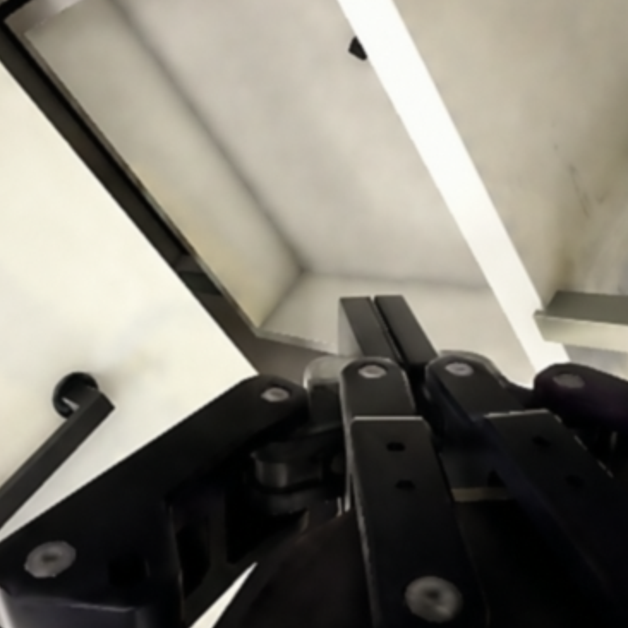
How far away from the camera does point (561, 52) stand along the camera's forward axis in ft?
0.68

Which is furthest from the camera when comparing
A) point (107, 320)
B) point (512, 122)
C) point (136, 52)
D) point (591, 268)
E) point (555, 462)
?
point (136, 52)

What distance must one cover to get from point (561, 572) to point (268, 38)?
36.4 cm

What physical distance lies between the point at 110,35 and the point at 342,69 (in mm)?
177

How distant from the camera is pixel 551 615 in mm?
82

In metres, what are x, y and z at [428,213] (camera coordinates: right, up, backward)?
(0.070, 0.062, -0.433)

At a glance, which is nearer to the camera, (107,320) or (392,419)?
(392,419)

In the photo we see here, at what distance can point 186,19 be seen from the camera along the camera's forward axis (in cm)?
42.5

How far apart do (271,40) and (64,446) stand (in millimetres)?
246

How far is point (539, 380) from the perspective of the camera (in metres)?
0.13

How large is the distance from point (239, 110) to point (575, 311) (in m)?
0.32

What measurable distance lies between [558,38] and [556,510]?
0.531ft

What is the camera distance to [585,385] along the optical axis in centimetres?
12.6

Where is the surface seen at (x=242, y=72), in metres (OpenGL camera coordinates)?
(-0.045, 0.152, -0.433)

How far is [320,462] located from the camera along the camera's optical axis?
0.416 feet

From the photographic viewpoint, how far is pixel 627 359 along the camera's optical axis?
0.831 feet

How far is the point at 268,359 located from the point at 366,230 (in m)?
0.15

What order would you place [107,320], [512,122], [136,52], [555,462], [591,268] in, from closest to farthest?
[555,462] → [512,122] → [591,268] → [107,320] → [136,52]

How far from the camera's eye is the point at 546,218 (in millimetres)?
210

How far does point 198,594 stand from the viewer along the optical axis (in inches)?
4.28

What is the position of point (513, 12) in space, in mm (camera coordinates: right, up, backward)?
(54, 82, -190)

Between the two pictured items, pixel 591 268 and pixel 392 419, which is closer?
pixel 392 419
